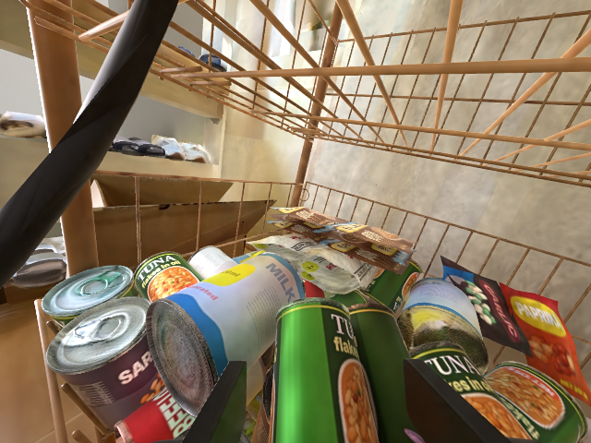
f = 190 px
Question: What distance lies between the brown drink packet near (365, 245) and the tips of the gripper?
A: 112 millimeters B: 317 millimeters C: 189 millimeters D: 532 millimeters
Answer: C

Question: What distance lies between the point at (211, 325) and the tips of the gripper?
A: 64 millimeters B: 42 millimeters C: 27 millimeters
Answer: A

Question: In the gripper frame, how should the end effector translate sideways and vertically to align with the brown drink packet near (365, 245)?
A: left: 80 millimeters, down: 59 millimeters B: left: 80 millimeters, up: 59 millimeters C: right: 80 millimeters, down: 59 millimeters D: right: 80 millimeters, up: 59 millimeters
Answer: D

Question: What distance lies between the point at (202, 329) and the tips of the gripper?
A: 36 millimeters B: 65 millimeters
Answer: B

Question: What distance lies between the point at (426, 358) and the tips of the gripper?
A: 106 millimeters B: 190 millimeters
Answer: A

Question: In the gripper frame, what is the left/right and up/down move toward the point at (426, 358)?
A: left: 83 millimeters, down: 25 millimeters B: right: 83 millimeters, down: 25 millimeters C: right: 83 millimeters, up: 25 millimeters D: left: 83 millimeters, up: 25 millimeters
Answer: B

